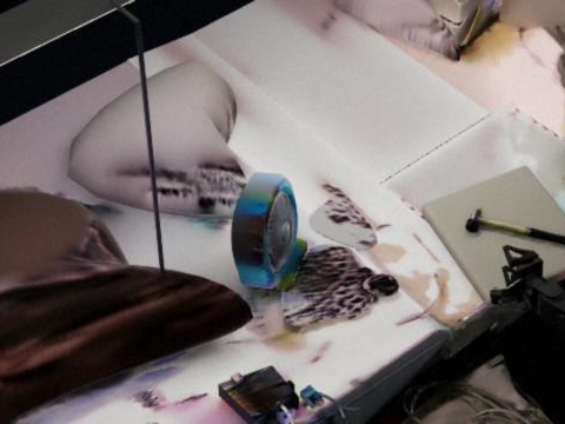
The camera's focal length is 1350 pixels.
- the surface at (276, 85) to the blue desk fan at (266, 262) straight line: 2.7 ft
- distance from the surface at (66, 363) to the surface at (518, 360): 5.1 ft
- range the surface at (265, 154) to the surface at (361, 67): 1.5 ft
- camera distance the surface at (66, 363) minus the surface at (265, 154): -2.1 ft
